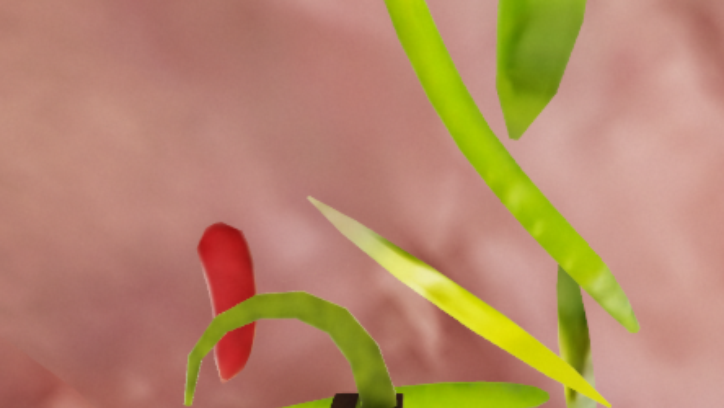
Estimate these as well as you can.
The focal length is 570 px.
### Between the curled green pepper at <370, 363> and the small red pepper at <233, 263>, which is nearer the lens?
curled green pepper

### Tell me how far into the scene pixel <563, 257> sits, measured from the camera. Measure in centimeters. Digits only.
18.7

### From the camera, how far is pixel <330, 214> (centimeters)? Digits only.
20.7

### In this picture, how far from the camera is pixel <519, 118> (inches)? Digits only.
7.0

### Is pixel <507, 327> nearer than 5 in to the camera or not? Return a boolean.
False

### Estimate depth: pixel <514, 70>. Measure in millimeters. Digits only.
173

